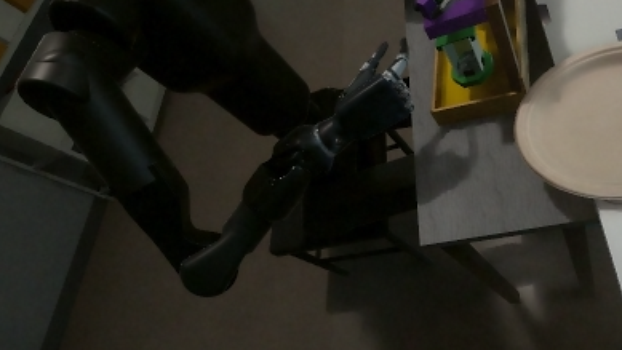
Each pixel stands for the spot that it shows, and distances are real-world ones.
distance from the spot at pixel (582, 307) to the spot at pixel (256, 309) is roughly 1.227 m
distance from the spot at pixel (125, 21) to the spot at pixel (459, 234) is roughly 0.563 m
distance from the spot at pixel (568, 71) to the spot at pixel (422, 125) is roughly 0.249 m
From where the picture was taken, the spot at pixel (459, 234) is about 0.551 m away.
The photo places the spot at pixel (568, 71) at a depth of 0.480 m.
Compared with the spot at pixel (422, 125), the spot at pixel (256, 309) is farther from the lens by 0.973 m.
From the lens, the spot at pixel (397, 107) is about 0.528 m away.
